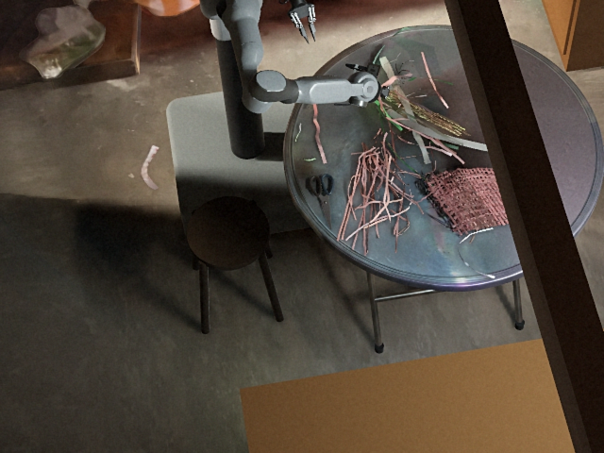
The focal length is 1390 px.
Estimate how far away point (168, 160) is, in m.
5.578
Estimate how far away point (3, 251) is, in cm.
538.1
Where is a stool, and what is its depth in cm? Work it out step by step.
Location: (226, 236)
Edges: (192, 268), (272, 255)
Apparent span = √((272 − 192)² + (268 − 255)²) = 81 px
True span ≈ 30.8 cm
Distance from the camera = focal length × true span / apparent span = 1390 × 30.8 / 81 = 528.5 cm
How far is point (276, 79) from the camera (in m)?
4.065
